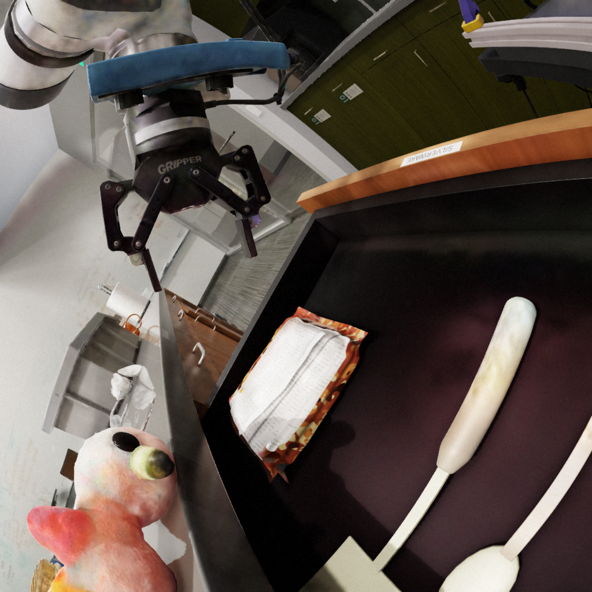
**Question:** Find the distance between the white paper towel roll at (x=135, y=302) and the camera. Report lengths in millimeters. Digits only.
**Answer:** 1528

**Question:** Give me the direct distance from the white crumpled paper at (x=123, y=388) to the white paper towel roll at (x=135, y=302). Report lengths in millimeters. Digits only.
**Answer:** 1126

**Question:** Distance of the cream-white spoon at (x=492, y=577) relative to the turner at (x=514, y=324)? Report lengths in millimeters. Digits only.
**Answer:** 148

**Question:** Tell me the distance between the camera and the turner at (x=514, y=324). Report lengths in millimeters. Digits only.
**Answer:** 152

